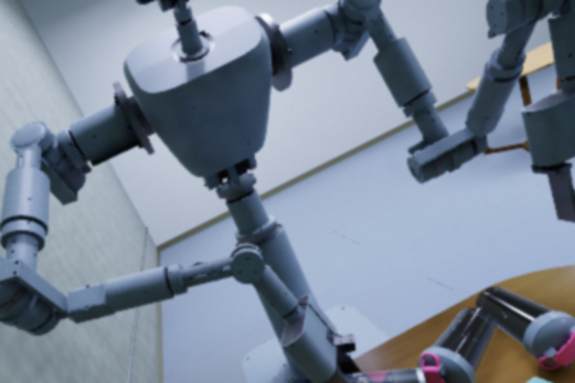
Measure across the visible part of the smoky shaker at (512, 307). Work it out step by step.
Actual span ~ 7.3 cm
Opposite edges: (497, 326), (521, 296)
Span in the image = sqrt((521 - 497)**2 + (326 - 296)**2) = 38 px
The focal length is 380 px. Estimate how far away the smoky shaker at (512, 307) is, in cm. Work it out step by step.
Distance = focal length * actual span / span in the image = 380 * 7.3 / 38 = 73.0 cm
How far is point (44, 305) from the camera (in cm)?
58.3
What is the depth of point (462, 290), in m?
1.86
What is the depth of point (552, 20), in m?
0.50
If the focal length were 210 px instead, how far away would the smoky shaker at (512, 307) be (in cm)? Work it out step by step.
Distance = focal length * actual span / span in the image = 210 * 7.3 / 38 = 40.3 cm
